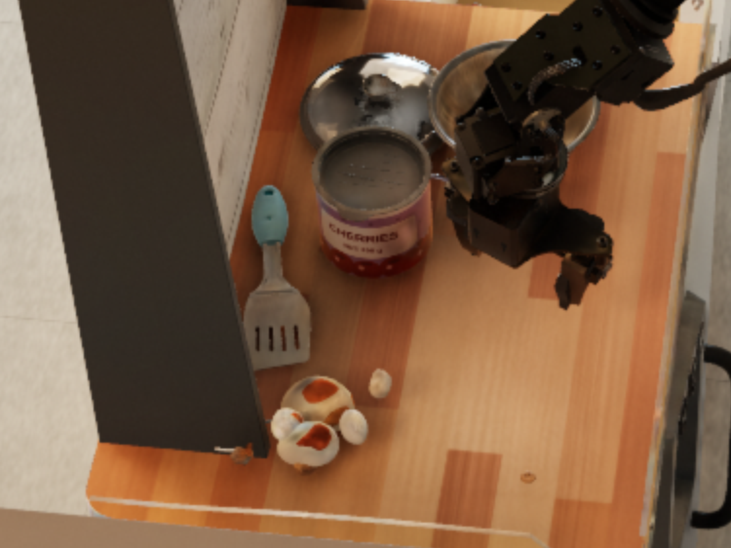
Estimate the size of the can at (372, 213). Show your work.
Actual size ≈ 8.3 cm
Edge pixels: (369, 125), (375, 278)
Size in the image = sqrt((375 - 369)^2 + (278 - 125)^2) = 153 px
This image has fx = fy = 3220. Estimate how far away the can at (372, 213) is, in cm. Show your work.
Distance from the camera = focal length * actual size / size in the image = 3220 * 8.3 / 153 = 174.7 cm
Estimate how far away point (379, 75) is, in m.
1.82
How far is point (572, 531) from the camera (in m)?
1.64
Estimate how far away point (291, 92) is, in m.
1.84
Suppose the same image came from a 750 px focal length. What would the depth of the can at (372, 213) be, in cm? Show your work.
Distance from the camera = focal length * actual size / size in the image = 750 * 8.3 / 153 = 40.7 cm
